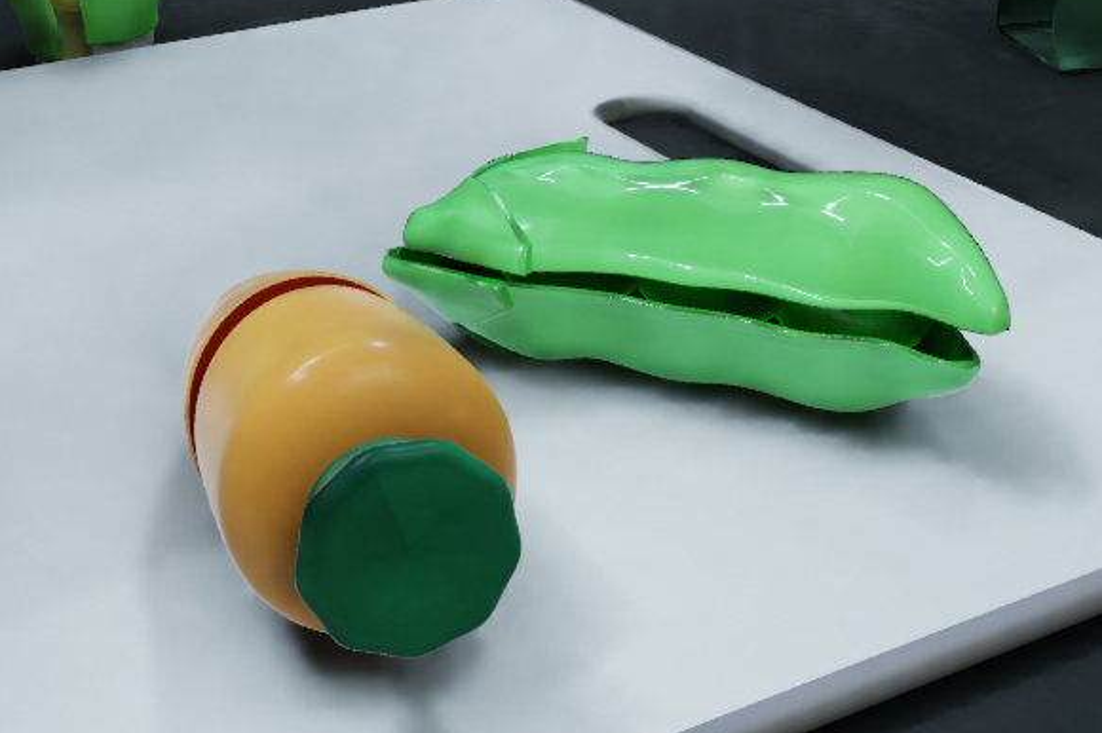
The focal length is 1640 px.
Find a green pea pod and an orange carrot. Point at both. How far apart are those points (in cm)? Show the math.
Green pea pod: at (844, 373), depth ~ 22.4 cm
Orange carrot: at (382, 424), depth ~ 17.8 cm
Gap in the image plane ~ 6.2 cm
Depth gap = 22.4 - 17.8 = 4.6 cm
Straight-line distance = sqrt(gap in the image plane**2 + depth gap**2) = sqrt(6.2**2 + 4.6**2) = 7.7 cm
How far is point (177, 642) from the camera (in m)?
0.194
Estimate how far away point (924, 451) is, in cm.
22.7
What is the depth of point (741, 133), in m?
0.347
